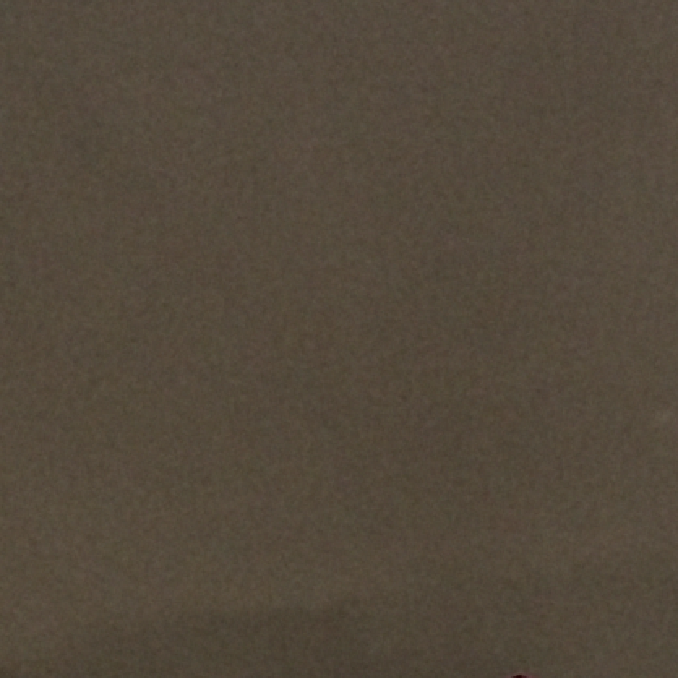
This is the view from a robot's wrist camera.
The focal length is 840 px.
Query: Compute the depth of the surface at (148, 339) in camera coordinates. (Unit: mm) Digits only.
Result: 151
Query: How far from the surface at (493, 633) is the surface at (154, 625) (mm)? Digits only.
Result: 73
Query: How far away does the surface at (154, 625) sit from the point where this was shot (mm)? Digits only.
Result: 178
Query: Please identify which of the surface at (223, 94) and the surface at (493, 633) is nearest the camera.
Result: surface at (223, 94)
Query: how far away is the surface at (438, 623) from the camera in this shot
(Unit: mm) Digits only.
Result: 170
